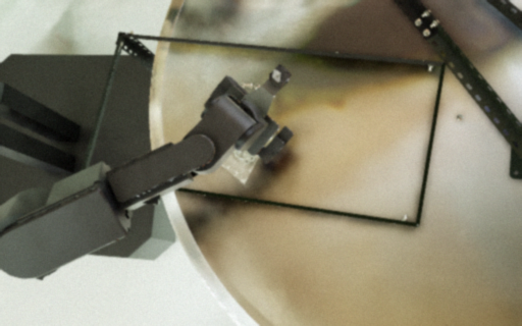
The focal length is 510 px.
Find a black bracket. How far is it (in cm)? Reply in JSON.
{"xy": [517, 164], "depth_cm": 84.1}
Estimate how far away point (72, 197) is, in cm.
65.8
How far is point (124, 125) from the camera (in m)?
1.508
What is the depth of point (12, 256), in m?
0.662
